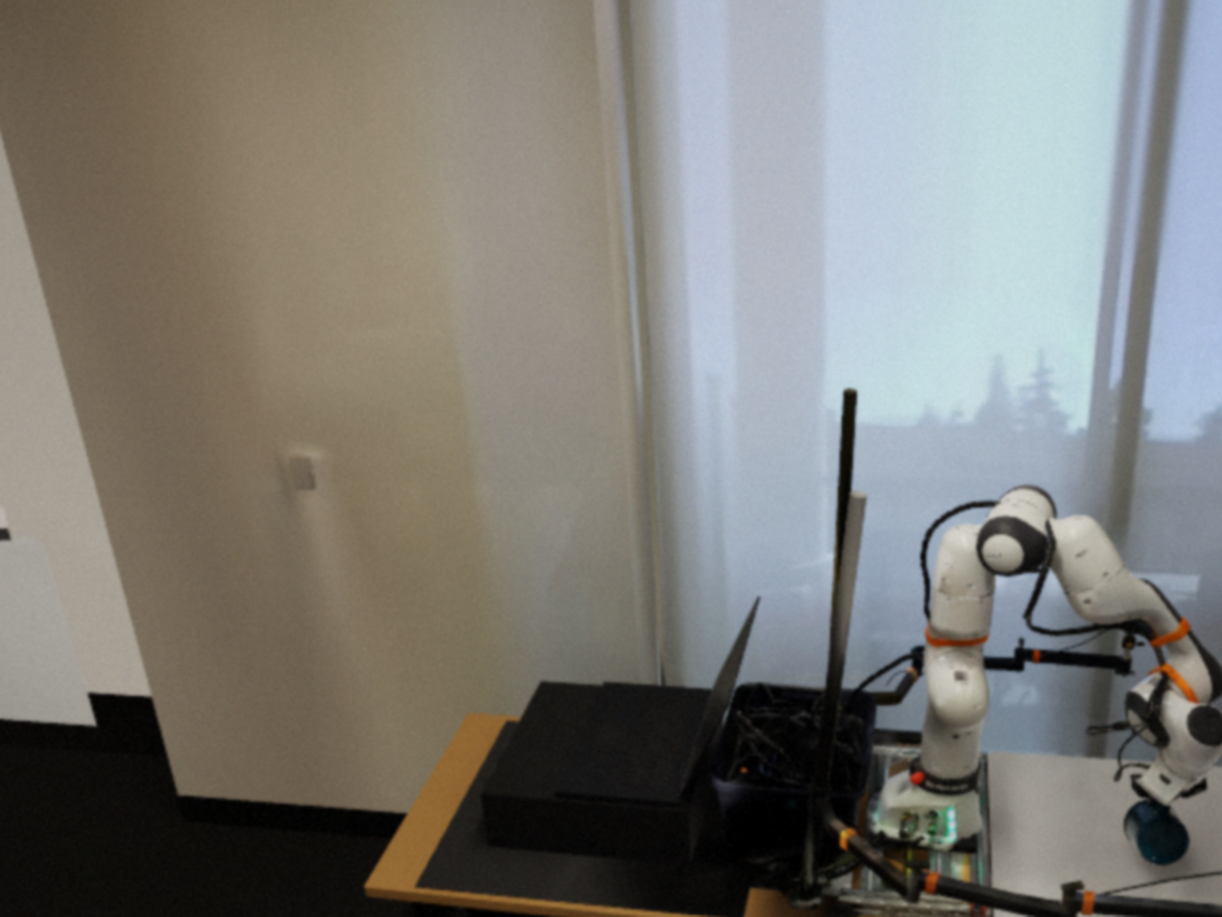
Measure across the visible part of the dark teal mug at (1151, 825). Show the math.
Actual size ≈ 13.2 cm
Opposite edges: (1135, 803), (1178, 861)
Size in pixels = √((1178 − 1135)² + (861 − 803)²) = 72 px
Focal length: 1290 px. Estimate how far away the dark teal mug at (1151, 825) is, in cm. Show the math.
Distance from the camera = focal length × actual size / size in pixels = 1290 × 13.2 / 72 = 236.5 cm
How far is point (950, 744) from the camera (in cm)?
239.8
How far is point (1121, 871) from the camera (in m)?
2.46
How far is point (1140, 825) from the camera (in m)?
2.42
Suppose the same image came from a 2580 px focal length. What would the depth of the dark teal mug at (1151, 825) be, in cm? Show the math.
Distance from the camera = focal length × actual size / size in pixels = 2580 × 13.2 / 72 = 473.0 cm
